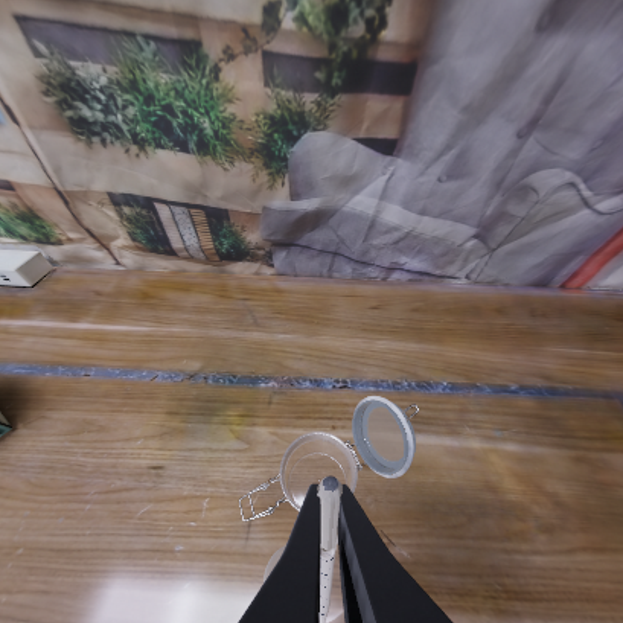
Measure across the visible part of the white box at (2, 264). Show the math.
Actual size ≈ 8.0 cm
Endpoints: (1, 286), (3, 250)
Size in the image = √((3 - 1)² + (286 - 250)²) = 36 px
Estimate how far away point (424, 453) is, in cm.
35.2
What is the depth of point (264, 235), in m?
0.486
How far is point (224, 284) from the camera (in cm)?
56.9
